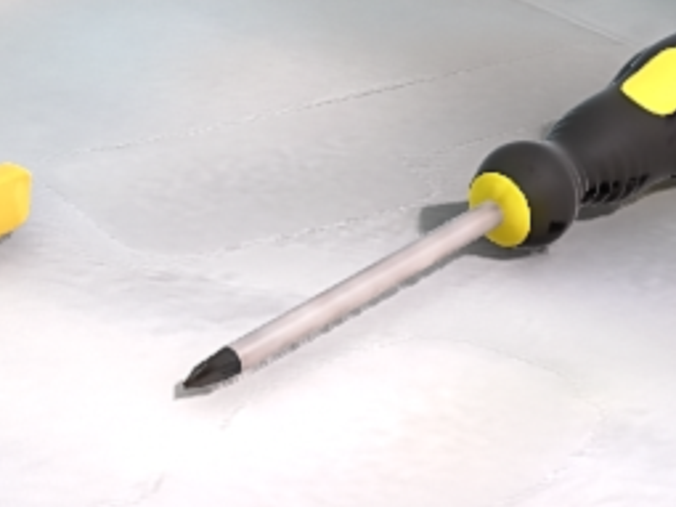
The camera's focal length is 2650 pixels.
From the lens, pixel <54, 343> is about 0.541 m away.
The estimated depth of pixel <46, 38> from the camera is 0.679 m.
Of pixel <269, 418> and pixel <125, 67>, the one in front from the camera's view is pixel <269, 418>.
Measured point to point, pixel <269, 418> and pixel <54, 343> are 0.050 m apart.
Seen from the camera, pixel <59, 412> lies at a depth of 0.516 m.
